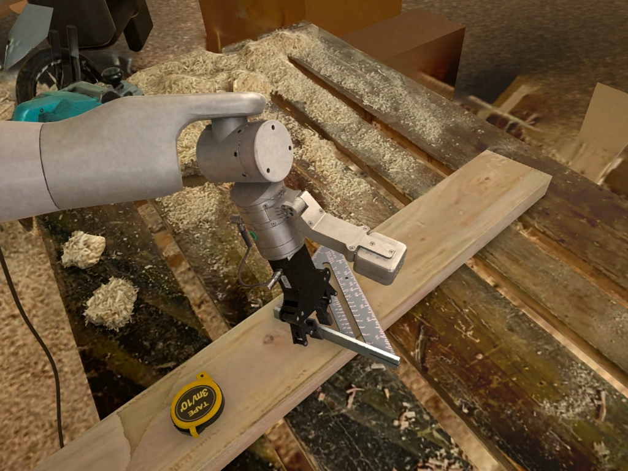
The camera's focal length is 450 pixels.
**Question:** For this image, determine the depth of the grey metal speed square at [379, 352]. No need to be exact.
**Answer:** 56 centimeters.

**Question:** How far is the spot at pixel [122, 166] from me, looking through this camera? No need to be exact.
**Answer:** 38 centimeters.

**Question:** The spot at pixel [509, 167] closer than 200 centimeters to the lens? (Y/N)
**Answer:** Y.

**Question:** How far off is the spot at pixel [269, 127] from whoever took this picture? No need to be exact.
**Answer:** 41 centimeters.

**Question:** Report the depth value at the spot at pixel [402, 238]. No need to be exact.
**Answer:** 72 centimeters.

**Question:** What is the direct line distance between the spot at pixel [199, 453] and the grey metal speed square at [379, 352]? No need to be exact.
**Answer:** 24 centimeters.

